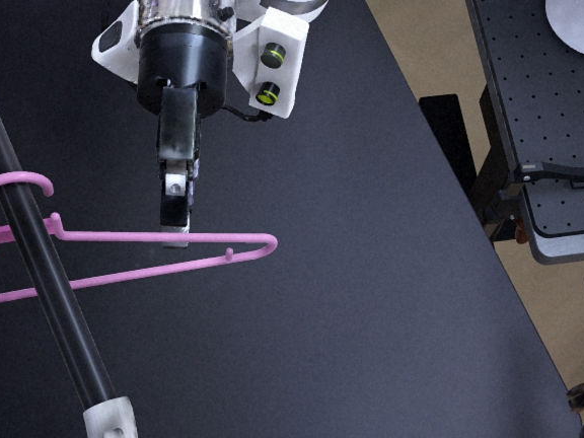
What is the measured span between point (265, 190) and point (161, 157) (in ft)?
2.280

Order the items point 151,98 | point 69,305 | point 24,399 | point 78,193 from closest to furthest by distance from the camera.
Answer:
point 69,305, point 151,98, point 24,399, point 78,193

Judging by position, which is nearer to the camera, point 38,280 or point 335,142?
point 38,280

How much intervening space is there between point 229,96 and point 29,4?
29.9 cm

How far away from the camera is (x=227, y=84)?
6.150ft

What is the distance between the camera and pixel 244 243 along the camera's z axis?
70.00 inches

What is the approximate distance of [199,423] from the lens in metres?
1.674

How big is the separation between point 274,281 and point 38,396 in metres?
0.318

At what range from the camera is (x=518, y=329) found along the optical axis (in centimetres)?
175.8

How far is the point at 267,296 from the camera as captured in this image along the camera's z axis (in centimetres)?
175.0

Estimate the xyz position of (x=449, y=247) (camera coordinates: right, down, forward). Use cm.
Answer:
(19.9, 3.7, 179.8)

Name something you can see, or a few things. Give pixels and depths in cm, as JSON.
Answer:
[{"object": "pink coat hanger", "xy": [190, 237], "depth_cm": 109.0}, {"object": "clothes rack", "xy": [48, 286], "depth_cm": 91.8}]

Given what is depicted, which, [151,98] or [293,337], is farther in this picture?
[293,337]

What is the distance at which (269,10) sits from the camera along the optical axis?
117.9 cm

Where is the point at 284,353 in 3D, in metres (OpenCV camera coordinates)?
(-0.009, 0.162, 1.720)

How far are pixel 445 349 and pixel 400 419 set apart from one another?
0.107m

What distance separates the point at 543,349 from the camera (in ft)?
5.738

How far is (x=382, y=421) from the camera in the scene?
1693 millimetres
